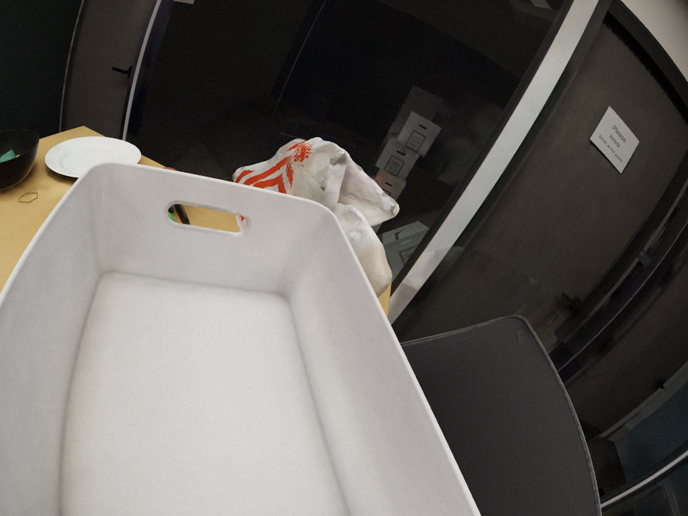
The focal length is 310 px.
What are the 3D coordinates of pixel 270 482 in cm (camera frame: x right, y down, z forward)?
(-7.0, 21.4, 23.3)

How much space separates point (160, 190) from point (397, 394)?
0.31 meters

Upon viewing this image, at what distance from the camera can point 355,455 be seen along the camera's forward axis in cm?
24.2

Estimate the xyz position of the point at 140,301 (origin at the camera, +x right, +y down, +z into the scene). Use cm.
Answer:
(-25.4, 5.4, 32.0)

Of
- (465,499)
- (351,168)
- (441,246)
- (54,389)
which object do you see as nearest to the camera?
(465,499)

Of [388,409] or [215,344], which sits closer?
[388,409]

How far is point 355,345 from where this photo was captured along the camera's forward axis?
27.6cm

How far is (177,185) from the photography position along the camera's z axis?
0.29 metres

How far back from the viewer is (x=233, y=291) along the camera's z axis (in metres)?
0.41

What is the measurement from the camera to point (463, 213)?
1.33 meters

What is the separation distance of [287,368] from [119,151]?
61.4 centimetres

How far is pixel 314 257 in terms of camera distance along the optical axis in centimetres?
38.4

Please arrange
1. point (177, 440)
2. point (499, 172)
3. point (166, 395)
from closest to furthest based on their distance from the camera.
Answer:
point (177, 440), point (166, 395), point (499, 172)

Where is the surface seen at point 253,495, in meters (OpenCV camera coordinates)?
(-0.083, 0.219, 0.215)

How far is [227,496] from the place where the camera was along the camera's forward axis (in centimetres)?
20.4

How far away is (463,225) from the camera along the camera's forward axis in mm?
1360

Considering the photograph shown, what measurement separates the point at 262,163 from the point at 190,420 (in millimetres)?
516

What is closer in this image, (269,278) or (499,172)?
(269,278)

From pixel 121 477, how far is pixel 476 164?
1484 millimetres

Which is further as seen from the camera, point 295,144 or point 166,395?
point 295,144

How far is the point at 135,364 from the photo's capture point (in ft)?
0.85

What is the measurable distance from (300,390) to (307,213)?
21.4cm

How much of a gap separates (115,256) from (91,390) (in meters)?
0.17
